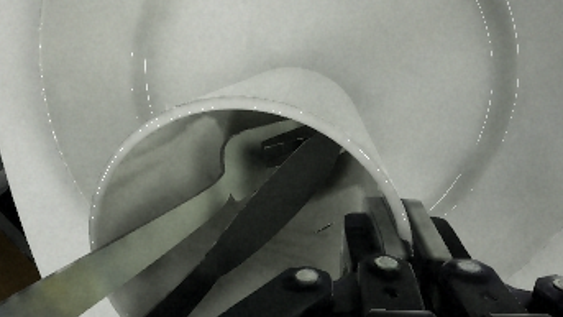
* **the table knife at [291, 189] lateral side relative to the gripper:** left
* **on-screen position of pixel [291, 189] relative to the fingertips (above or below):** above
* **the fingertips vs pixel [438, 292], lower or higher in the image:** higher
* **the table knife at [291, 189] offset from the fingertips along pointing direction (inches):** 1.4
